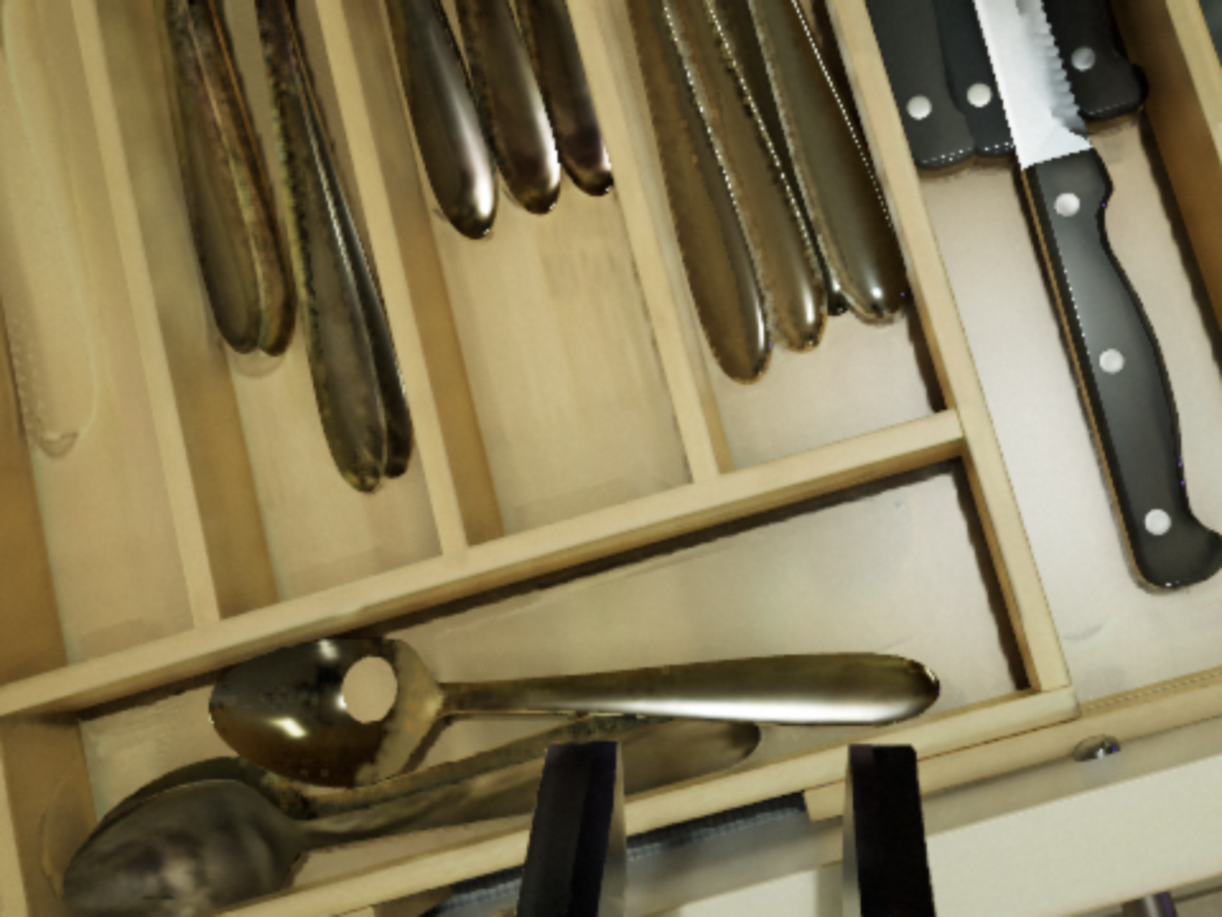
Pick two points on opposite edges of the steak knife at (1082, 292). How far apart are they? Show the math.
Physical span ~ 1.8 cm
Edge pixels: (1056, 301), (1130, 278)
Span in the image = sqrt((1130 - 1056)**2 + (301 - 278)**2) = 77 px
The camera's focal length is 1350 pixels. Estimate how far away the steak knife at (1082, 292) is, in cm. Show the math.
Distance from the camera = focal length * physical span / span in the image = 1350 * 1.8 / 77 = 31.6 cm
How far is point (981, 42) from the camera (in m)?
0.34
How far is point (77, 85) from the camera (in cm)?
36.6
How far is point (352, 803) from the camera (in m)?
0.32
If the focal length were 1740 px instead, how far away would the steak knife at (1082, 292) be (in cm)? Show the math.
Distance from the camera = focal length * physical span / span in the image = 1740 * 1.8 / 77 = 40.7 cm
